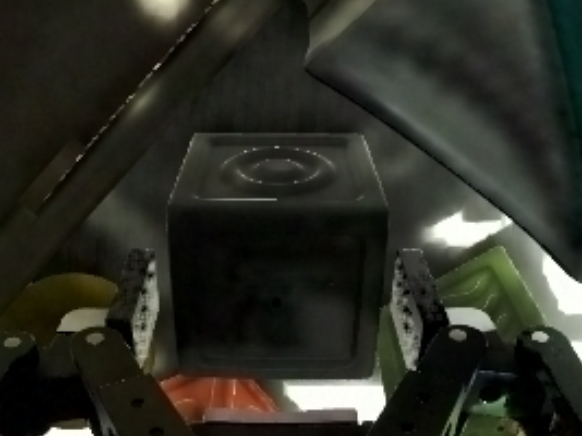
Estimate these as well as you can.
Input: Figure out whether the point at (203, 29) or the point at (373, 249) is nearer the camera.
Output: the point at (203, 29)
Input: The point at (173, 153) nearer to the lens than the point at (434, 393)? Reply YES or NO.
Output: NO
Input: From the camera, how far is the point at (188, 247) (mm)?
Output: about 156mm
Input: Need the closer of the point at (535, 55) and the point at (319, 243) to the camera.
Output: the point at (535, 55)
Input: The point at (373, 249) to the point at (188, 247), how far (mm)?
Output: about 45mm
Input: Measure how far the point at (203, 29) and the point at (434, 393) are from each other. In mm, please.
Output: about 89mm
